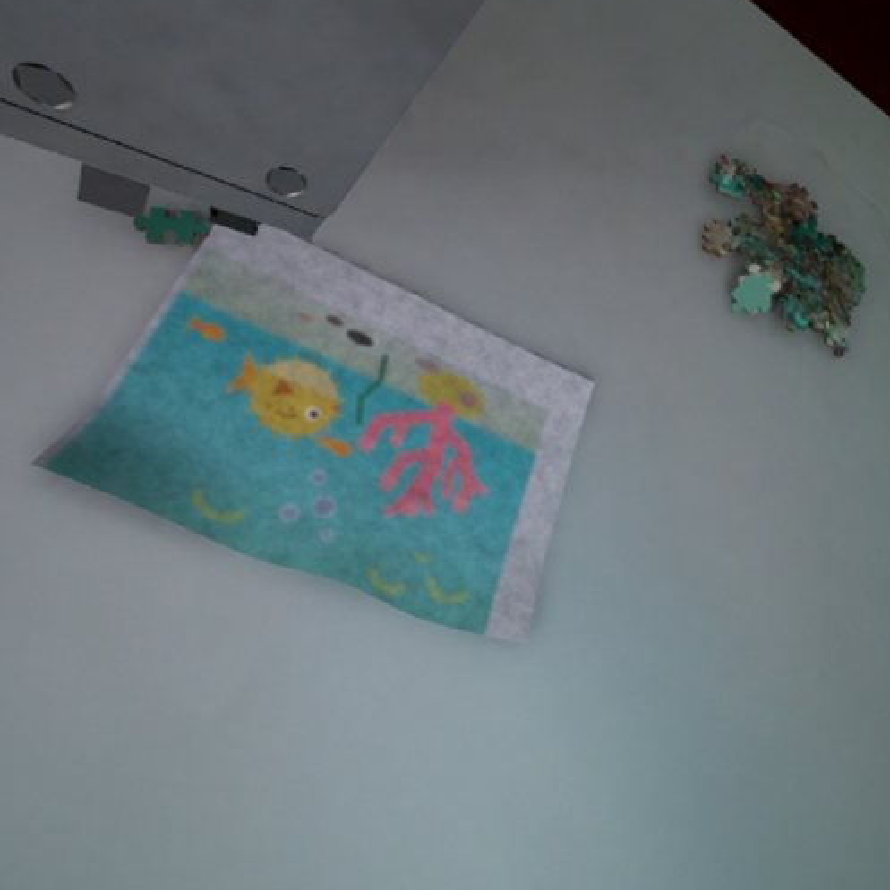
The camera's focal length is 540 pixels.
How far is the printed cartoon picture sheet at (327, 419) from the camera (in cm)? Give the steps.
Actual span ≈ 14.3 cm
Endpoints: (138, 339), (554, 516)
Span in the image = √((554 − 138)² + (516 − 339)²) = 452 px
Distance from the camera = focal length × actual span / span in the image = 540 × 14.3 / 452 = 17.1 cm
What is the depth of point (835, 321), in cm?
25.7
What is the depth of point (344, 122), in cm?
6.8
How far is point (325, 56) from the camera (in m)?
0.06
